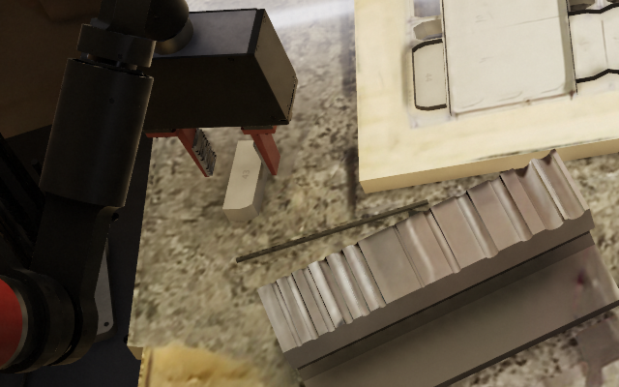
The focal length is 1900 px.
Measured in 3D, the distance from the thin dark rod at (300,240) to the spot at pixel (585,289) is 0.24m.
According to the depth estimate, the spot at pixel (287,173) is 1.55m from the camera.
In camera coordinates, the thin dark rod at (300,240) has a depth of 1.51m.
